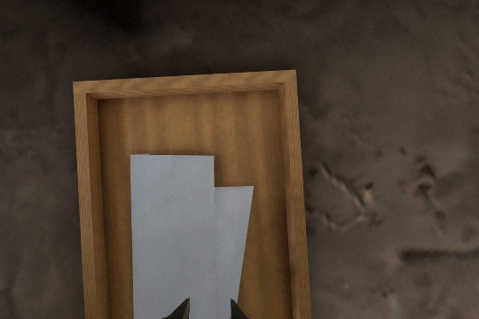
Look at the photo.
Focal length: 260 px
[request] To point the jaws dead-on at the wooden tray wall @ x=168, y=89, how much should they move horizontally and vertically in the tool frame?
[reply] 2.8 centimeters left; 13.2 centimeters up
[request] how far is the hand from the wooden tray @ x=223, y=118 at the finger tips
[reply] 12.1 centimeters
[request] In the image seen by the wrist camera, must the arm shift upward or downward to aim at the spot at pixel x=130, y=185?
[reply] Up
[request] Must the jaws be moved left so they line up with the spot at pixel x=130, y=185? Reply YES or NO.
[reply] YES
